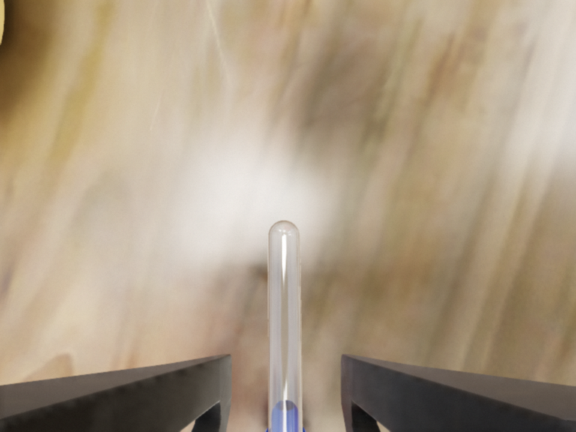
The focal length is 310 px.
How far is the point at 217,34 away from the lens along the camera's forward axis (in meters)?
0.115

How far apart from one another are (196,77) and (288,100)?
0.116 ft

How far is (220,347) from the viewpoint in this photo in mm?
116

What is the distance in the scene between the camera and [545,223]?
0.115m

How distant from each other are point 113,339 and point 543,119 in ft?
0.593

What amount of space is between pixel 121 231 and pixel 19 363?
6.3cm

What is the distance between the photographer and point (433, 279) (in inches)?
4.53

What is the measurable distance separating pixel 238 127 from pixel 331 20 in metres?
0.053

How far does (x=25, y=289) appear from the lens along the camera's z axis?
116 mm

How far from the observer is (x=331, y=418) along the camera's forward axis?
11.6 centimetres

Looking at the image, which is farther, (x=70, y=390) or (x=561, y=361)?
(x=561, y=361)

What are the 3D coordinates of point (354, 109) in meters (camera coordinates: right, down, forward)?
(0.025, -0.040, 0.115)

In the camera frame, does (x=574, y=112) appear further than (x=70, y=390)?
Yes

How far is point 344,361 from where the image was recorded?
84 millimetres

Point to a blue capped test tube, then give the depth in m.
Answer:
(282, 342), 0.103 m

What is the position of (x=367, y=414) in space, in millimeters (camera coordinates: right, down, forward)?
(19, 49, 75)

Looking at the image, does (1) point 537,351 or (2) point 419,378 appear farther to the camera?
(1) point 537,351

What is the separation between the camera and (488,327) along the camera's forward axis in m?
0.115
